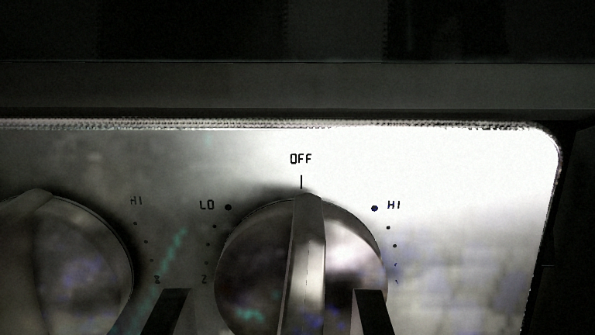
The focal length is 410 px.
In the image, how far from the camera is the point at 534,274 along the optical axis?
0.433ft

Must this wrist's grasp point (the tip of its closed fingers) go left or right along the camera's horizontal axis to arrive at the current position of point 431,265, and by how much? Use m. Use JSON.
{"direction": "right", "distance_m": 0.050}

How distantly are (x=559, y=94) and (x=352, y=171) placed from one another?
0.212 ft

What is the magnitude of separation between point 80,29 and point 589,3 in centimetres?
15.4

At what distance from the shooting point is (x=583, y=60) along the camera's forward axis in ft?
0.40

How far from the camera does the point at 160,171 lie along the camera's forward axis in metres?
0.12

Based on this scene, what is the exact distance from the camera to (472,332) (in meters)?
0.14

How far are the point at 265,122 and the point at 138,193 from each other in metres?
0.04

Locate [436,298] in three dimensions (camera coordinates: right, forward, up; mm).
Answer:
(46, 136, -43)

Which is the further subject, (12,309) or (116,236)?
(116,236)

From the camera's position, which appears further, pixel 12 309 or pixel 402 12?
pixel 402 12

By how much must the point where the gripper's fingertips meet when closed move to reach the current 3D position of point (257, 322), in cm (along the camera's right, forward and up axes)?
(-0.5, 0.7, -0.4)

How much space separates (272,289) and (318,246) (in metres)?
0.03

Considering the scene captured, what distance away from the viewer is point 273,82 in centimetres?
12.2

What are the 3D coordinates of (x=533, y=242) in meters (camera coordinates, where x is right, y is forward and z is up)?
(0.074, 0.128, -0.023)

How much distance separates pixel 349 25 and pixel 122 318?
0.12 m

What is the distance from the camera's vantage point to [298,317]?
3.75 inches

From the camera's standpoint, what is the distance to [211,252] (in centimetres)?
13.1

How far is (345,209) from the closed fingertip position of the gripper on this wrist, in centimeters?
3.6

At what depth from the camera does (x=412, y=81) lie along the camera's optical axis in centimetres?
12.1

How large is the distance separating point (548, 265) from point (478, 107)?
0.07 m

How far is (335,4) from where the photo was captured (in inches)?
4.91

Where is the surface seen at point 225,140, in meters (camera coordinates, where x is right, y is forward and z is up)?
(-0.021, 0.119, 0.008)
